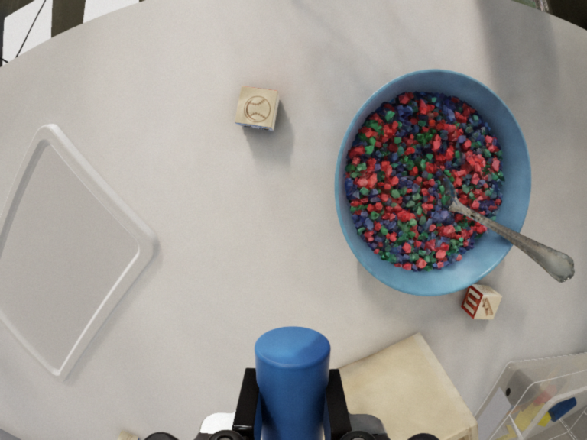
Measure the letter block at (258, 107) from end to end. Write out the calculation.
Physical size ≈ 3.1 cm
Edges: (237, 104), (276, 111)
Size in pixels = √((276 - 237)² + (111 - 104)²) = 40 px
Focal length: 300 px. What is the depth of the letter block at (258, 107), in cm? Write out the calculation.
Depth = focal length · physical size / size in pixels = 300 · 3.1 / 40 = 23.2 cm
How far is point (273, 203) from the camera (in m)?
0.270
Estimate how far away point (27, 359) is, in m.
0.322
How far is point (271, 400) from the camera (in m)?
0.098
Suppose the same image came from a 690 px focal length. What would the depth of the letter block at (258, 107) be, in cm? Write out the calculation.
Depth = focal length · physical size / size in pixels = 690 · 3.1 / 40 = 53.5 cm
